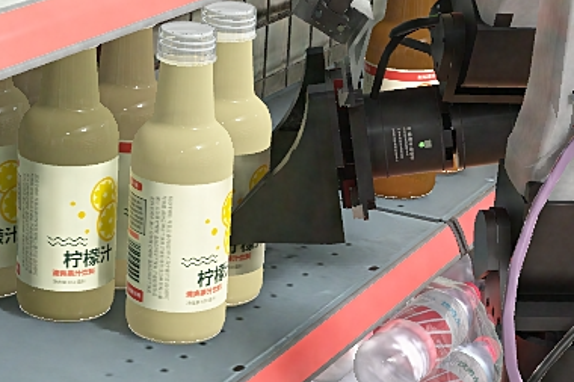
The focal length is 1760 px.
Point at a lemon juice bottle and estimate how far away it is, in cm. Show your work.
Position in the image: (166, 191)
Edges: (173, 343), (186, 56)
Apparent span = √((186 − 173)² + (343 − 56)²) = 287 px
Real span ≈ 18.3 cm
Depth = focal length × real span / apparent span = 1760 × 18.3 / 287 = 112.2 cm
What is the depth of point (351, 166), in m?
1.176
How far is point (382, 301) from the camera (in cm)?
123.5
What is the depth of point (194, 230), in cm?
108.8
